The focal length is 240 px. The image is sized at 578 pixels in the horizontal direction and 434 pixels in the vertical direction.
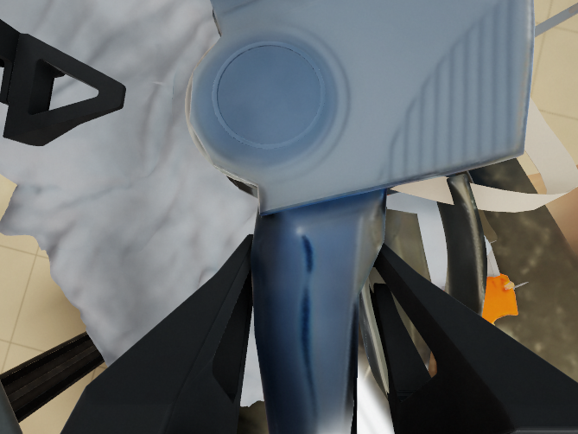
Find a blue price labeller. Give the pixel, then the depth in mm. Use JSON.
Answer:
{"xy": [440, 99], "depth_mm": 88}

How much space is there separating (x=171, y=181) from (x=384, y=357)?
0.260m

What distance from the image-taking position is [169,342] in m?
0.057

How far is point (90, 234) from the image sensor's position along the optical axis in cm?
27.7

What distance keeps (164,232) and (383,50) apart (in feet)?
0.849

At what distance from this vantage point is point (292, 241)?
0.316 ft

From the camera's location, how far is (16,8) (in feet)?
0.940

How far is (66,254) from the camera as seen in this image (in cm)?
27.8

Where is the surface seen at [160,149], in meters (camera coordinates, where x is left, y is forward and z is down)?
(0.142, 0.271, -0.075)

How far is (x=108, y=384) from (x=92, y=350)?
85.8cm

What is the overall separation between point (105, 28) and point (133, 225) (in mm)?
226

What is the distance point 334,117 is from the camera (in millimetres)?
89

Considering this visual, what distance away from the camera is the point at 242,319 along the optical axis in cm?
10.0

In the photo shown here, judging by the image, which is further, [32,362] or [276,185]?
[32,362]

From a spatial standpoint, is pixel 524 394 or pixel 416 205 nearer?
pixel 524 394

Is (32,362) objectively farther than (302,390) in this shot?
Yes

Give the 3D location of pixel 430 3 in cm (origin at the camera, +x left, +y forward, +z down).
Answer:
(-5.5, 9.1, -8.3)

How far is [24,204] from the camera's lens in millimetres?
283
